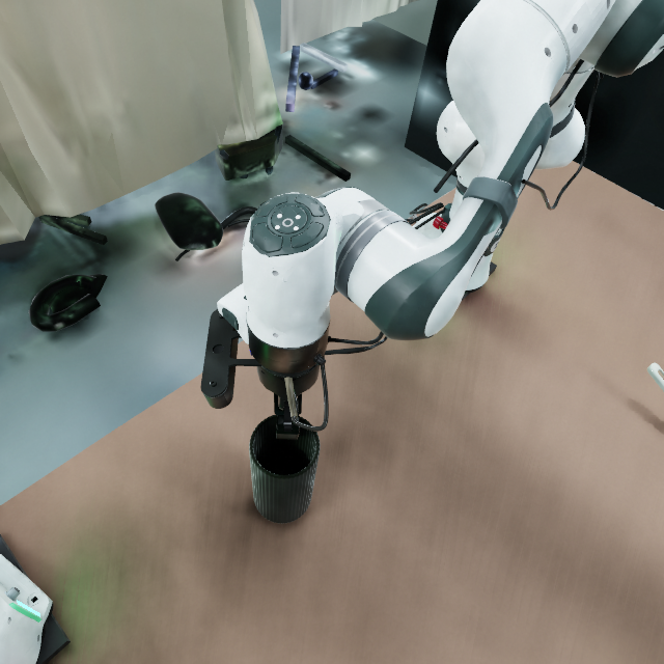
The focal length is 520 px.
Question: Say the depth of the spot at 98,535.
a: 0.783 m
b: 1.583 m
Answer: a

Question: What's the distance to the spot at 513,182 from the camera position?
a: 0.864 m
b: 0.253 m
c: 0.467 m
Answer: c

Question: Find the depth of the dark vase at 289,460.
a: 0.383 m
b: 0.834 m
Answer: b

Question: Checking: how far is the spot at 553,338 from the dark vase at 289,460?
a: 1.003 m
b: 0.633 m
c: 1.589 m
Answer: b

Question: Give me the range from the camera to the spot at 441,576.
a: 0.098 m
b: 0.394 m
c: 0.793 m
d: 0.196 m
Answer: c

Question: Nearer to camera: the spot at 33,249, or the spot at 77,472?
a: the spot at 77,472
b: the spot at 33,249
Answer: a

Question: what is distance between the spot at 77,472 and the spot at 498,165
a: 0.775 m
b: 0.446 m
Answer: a

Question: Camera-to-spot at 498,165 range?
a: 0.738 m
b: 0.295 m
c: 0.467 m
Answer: c

